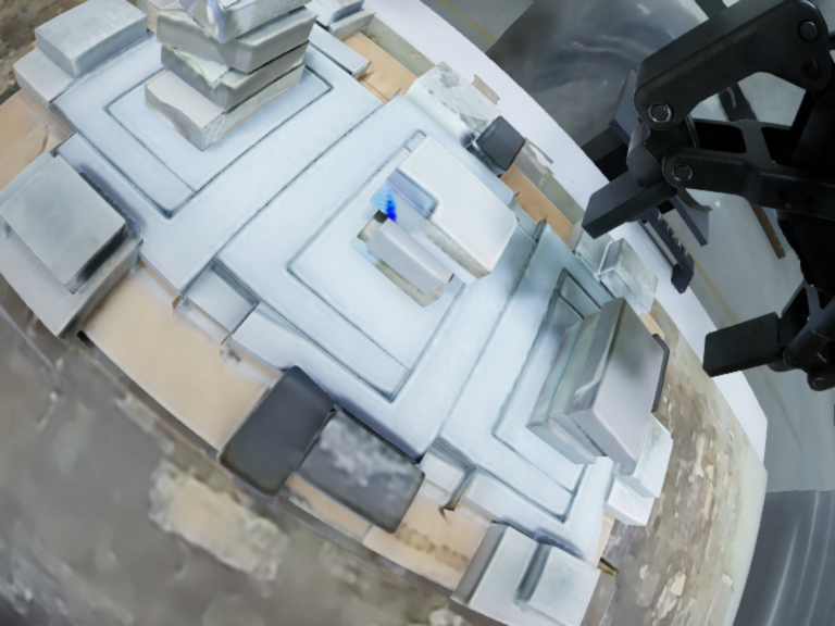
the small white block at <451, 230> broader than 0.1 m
Nope.

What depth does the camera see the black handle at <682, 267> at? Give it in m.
Approx. 0.431 m.

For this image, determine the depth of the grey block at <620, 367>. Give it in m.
Approx. 0.217 m.

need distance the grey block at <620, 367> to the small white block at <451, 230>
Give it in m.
Approx. 0.124 m.

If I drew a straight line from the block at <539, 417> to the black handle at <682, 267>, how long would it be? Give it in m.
Approx. 0.330 m.

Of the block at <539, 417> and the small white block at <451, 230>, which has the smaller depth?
The small white block.

